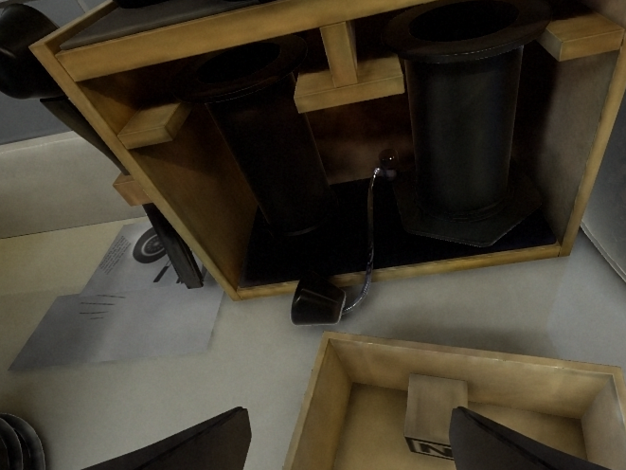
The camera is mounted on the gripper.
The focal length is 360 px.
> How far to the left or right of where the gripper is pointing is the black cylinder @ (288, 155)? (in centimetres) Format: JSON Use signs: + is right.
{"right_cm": -4.1}
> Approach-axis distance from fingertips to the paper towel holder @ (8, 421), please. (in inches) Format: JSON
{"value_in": 4.0}
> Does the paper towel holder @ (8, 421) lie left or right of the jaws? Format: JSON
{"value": "left"}
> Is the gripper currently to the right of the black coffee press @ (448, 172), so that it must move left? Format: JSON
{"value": false}
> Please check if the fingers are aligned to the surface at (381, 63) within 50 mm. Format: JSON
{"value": false}
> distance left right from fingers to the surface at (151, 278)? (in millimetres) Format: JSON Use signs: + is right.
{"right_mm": -180}
